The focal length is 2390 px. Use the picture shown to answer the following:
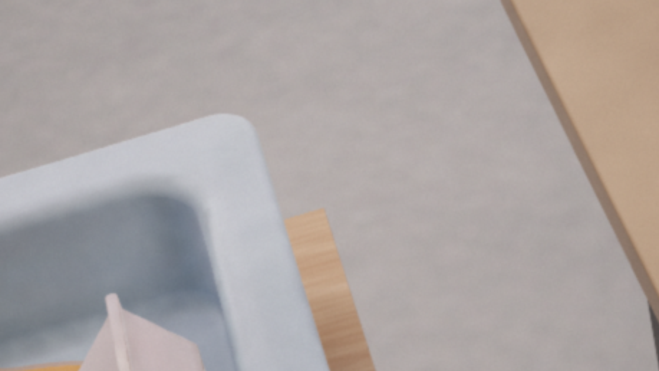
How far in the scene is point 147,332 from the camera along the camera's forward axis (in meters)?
0.724

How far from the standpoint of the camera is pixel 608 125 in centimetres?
99.4

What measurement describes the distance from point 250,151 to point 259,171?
0.012 meters

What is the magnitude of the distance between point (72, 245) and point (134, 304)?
1.34 inches

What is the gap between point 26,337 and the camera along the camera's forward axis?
87.1 centimetres

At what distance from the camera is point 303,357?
0.759 meters

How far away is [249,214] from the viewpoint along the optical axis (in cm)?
81.9

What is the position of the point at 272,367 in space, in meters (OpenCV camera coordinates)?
(-0.018, 0.058, 0.759)

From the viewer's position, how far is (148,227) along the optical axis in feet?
2.813

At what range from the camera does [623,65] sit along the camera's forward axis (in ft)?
3.354

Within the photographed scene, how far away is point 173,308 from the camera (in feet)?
2.862

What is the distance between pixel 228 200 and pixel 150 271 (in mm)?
56

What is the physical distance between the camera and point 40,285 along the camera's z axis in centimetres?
86.2

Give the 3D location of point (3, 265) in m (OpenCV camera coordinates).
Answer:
(-0.117, 0.029, 0.855)

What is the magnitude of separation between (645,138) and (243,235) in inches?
9.29

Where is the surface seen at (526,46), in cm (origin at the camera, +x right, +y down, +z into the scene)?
(8.8, -6.2, 107.0)
